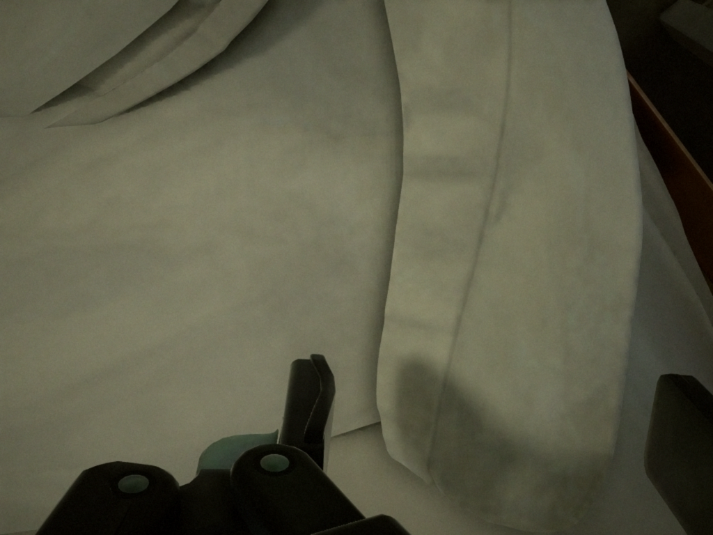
Q1. If I'm looking through this camera, how far away is the spot at (420, 25)?
Options: 170mm | 80mm
A1. 170mm

Q2. Can you measure the spot at (299, 424) to the spot at (455, 109)?
Options: 142mm | 39mm | 271mm | 75mm
A2. 75mm

Q3. Straight-line distance, the spot at (578, 205) to the spot at (331, 137)?
Options: 122mm | 57mm | 83mm
A3. 57mm

Q4. Need depth of the spot at (299, 424) from the camera.
Options: 225mm | 81mm | 373mm | 135mm
A4. 135mm

Q5. What's the distance from my viewpoint to the spot at (455, 109)?
Options: 383mm | 174mm
A5. 174mm

Q6. Measure how far the spot at (420, 25) and the spot at (325, 312) are from each other.
Options: 69mm | 43mm | 111mm | 177mm
A6. 69mm

